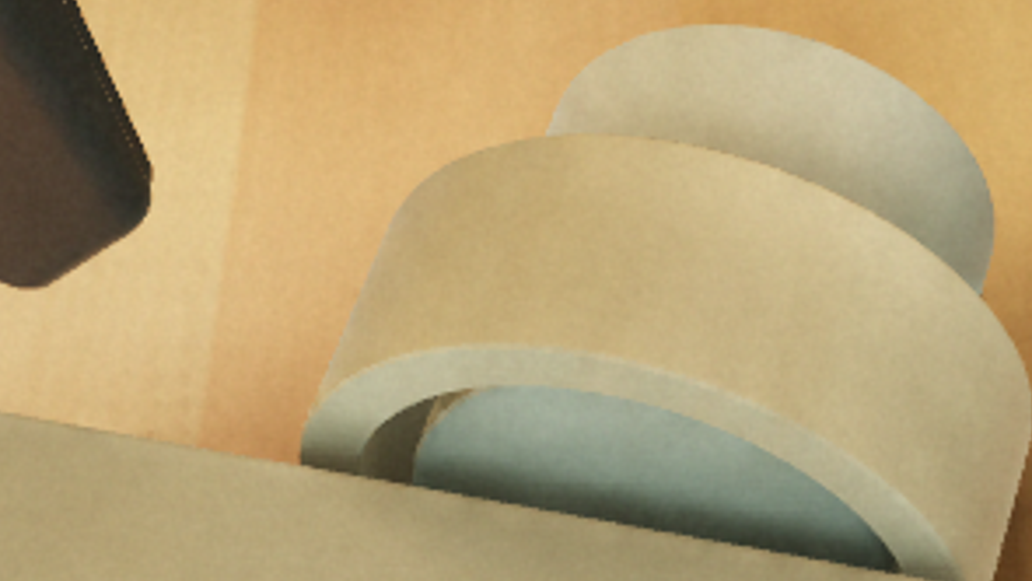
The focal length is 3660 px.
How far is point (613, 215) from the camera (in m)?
0.20
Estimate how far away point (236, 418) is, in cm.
23.8
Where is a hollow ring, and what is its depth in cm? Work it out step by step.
Pixel: (781, 306)
Opposite edges: (363, 280), (1031, 402)
Size in pixels = √((1031 − 363)² + (402 − 280)²) = 679 px
Real size ≈ 3.8 cm
Depth = focal length × real size ÷ size in pixels = 3660 × 3.8 ÷ 679 = 20.5 cm
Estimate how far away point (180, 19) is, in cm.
25.8
